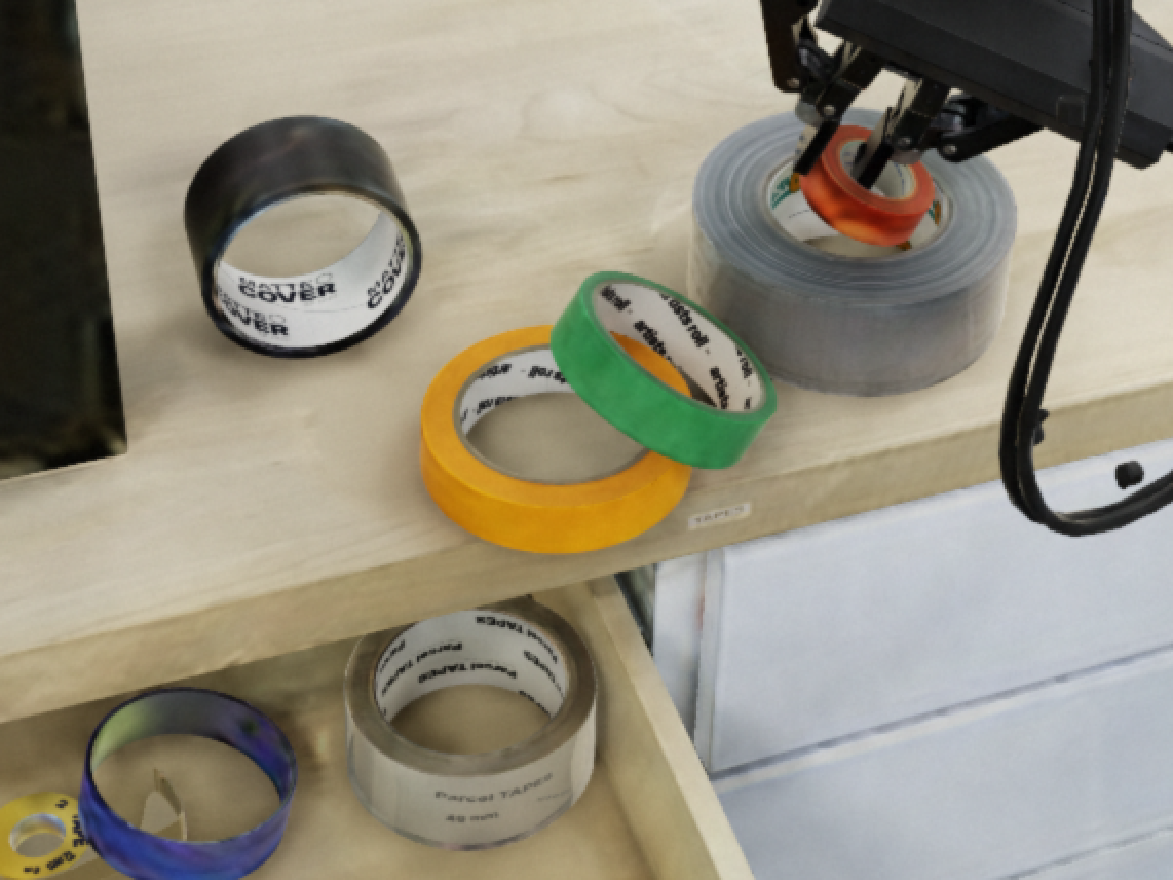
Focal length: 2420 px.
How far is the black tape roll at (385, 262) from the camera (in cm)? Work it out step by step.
True size ≈ 10.0 cm
Edges: (273, 119), (332, 353)
Size in the image = √((332 − 273)² + (353 − 119)²) = 241 px
Distance = focal length × true size ÷ size in the image = 2420 × 10.0 ÷ 241 = 100.4 cm
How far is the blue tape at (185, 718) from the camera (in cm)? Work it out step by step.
True size ≈ 8.2 cm
Edges: (84, 770), (291, 807)
Size in the image = √((291 − 84)² + (807 − 770)²) = 210 px
Distance = focal length × true size ÷ size in the image = 2420 × 8.2 ÷ 210 = 94.5 cm
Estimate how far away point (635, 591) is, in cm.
103.2
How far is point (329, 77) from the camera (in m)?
1.160
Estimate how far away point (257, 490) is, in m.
0.931
